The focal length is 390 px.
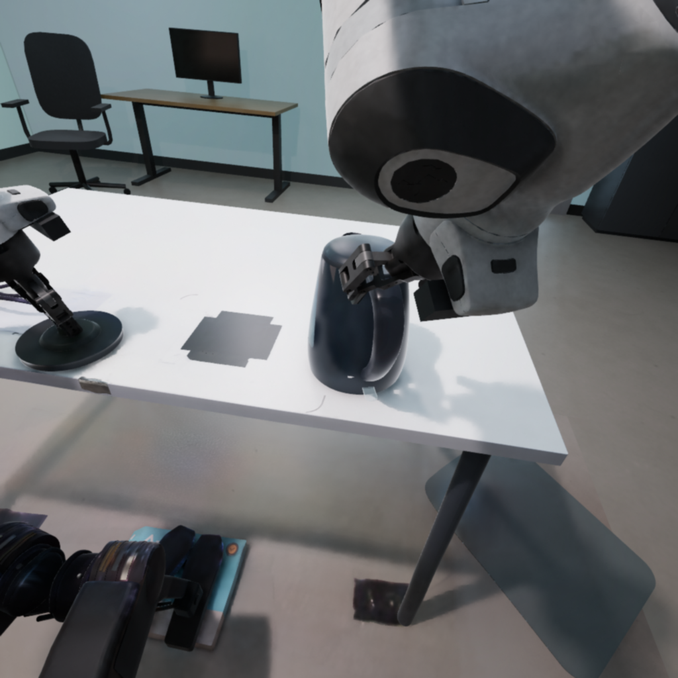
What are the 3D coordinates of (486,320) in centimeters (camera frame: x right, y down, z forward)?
(29.4, -3.8, 78.4)

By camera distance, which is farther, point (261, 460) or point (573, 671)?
point (261, 460)

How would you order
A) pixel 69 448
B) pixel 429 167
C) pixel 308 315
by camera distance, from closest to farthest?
1. pixel 429 167
2. pixel 308 315
3. pixel 69 448

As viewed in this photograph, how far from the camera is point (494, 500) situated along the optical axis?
1306 millimetres

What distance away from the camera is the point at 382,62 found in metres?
0.17

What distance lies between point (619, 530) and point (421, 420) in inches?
45.34

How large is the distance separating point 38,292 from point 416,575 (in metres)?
0.88

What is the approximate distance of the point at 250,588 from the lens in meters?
1.05

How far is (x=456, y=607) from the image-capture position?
104.7 cm

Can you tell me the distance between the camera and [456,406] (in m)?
0.59

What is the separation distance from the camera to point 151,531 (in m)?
1.12

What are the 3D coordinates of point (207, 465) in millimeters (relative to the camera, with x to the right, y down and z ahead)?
(-449, 431, 1343)

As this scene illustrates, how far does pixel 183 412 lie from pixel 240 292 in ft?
2.97

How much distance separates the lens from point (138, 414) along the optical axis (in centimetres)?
149.9

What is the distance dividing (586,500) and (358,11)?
157.9cm

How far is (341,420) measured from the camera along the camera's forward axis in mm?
551

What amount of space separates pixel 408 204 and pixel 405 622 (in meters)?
1.10

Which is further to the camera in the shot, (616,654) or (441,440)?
(616,654)

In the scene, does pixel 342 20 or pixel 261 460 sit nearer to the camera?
pixel 342 20

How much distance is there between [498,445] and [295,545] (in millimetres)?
838

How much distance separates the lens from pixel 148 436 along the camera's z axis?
1422mm

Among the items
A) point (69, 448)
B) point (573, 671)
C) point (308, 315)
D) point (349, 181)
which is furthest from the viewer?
point (69, 448)

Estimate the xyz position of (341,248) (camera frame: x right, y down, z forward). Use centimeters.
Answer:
(0.3, -12.1, 52.5)
